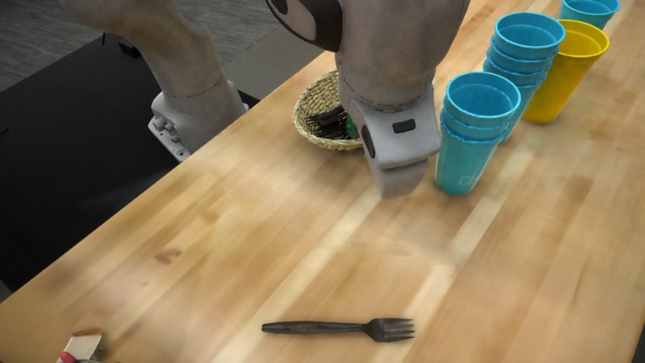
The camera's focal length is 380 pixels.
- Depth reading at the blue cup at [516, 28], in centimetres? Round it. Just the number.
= 47
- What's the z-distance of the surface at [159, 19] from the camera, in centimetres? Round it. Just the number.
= 49
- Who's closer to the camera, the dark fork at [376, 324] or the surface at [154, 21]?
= dark fork at [376, 324]
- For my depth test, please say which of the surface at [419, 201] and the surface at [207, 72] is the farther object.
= surface at [207, 72]
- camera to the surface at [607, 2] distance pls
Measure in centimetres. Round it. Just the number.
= 57
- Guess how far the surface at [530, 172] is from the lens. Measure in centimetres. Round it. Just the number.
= 52
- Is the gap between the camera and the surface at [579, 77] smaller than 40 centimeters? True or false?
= False.
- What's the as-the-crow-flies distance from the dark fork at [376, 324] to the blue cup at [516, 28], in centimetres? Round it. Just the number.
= 40
